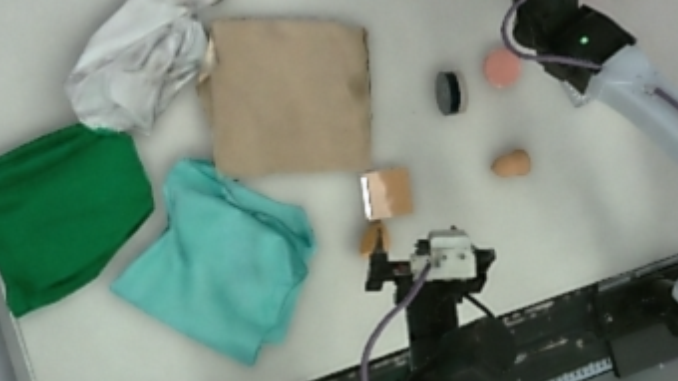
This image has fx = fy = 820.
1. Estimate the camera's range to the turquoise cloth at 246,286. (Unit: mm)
1122 millimeters
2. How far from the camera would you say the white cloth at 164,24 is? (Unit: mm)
1081 millimeters
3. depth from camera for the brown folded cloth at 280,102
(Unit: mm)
1125 millimeters
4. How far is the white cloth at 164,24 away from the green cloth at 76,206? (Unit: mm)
269 millimeters
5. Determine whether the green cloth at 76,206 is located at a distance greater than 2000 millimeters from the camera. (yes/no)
no
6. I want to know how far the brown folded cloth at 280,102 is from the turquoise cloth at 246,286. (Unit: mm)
256 millimeters
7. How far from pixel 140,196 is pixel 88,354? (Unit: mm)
225 millimeters
